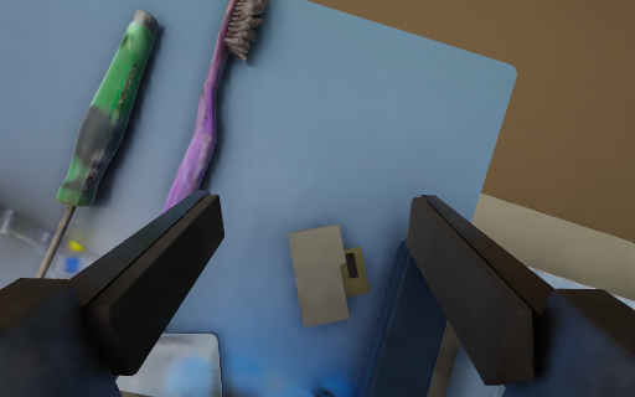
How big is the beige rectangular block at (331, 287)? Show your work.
Actual span ≈ 4.2 cm
Edge pixels: (321, 227), (338, 321)
Span in pixels = sqrt((338 - 321)^2 + (321 - 227)^2) = 96 px
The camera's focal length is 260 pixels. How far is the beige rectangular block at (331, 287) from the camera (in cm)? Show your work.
Distance = focal length * actual span / span in pixels = 260 * 4.2 / 96 = 11.4 cm
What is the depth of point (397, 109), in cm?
12.5
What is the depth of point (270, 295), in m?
0.117
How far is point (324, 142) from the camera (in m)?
0.123
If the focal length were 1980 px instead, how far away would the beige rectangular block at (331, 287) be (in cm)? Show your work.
Distance = focal length * actual span / span in pixels = 1980 * 4.2 / 96 = 86.6 cm
